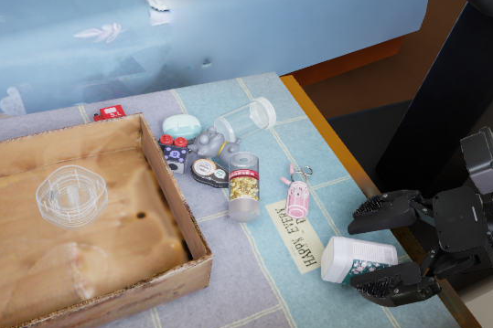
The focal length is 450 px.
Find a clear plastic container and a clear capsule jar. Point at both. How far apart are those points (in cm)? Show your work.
Clear plastic container: at (73, 204), depth ≈ 54.3 cm
Clear capsule jar: at (248, 169), depth ≈ 61.8 cm
Difference across the image ≈ 21.3 cm
Depth difference = 61.8 - 54.3 = 7.5 cm
Distance = sqrt(difference across the image^2 + depth difference^2) = sqrt(21.3^2 + 7.5^2) = 22.6 cm
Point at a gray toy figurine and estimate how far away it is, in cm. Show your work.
Pixel: (206, 148)
Edge pixels: (209, 157), (219, 133)
Span in pixels = sqrt((219 - 209)^2 + (157 - 133)^2) = 26 px
Actual span ≈ 4.0 cm
Depth = focal length * actual span / span in pixels = 450 * 4.0 / 26 = 69.2 cm
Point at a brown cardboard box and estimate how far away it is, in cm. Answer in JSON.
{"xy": [139, 234], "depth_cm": 57.3}
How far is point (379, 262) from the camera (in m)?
0.547
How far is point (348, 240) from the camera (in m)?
0.560
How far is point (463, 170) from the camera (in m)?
1.026
